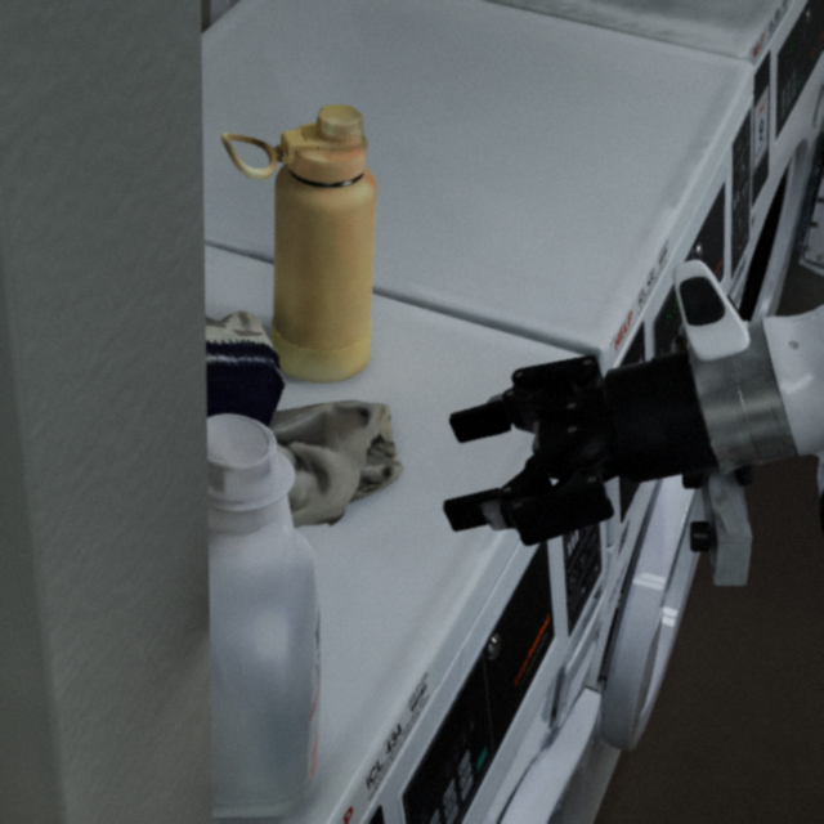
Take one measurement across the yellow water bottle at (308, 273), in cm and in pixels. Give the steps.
Actual size ≈ 9.0 cm
Endpoints: (274, 272), (373, 275)
Apparent size = √((373 - 274)² + (275 - 272)²) = 99 px
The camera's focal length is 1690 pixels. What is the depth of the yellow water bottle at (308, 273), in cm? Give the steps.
Distance = focal length · actual size / apparent size = 1690 · 9.0 / 99 = 153.6 cm
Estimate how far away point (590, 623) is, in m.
1.730
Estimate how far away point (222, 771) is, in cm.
113.4
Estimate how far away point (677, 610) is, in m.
2.416
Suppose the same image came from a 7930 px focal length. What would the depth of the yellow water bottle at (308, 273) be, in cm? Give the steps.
Distance = focal length · actual size / apparent size = 7930 · 9.0 / 99 = 720.9 cm
